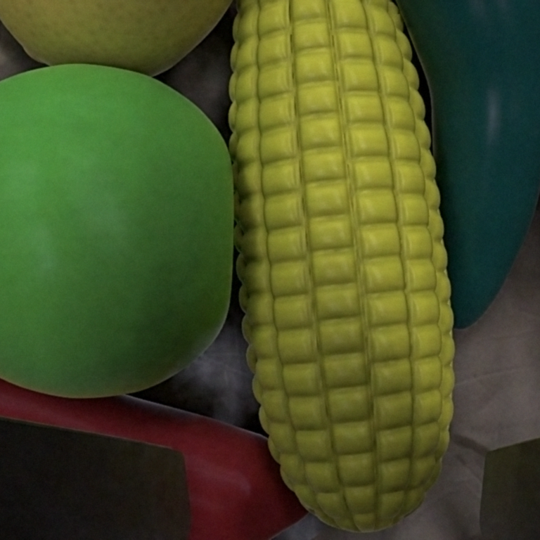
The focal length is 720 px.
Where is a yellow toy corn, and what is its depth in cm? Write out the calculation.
Position in the image: (320, 369)
Endpoints: (237, 272), (446, 253)
Size in pixels = sqrt((446 - 237)**2 + (272 - 253)**2) = 210 px
Physical size ~ 2.9 cm
Depth = focal length * physical size / size in pixels = 720 * 2.9 / 210 = 9.9 cm
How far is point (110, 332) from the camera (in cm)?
8.2
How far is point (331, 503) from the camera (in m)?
0.095
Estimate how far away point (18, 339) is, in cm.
8.1
